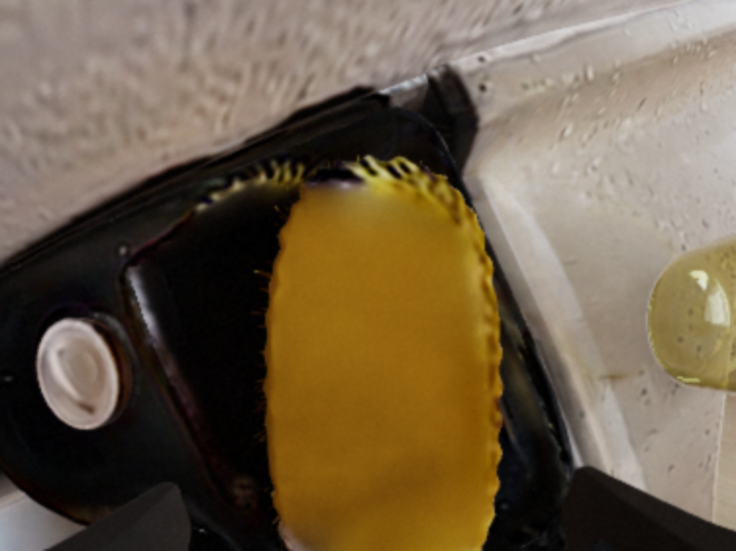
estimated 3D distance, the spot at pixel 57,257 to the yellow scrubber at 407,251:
10.6 centimetres
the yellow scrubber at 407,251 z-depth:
10.9 centimetres
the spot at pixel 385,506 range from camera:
10.2 centimetres
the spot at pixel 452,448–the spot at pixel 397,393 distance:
1.9 centimetres
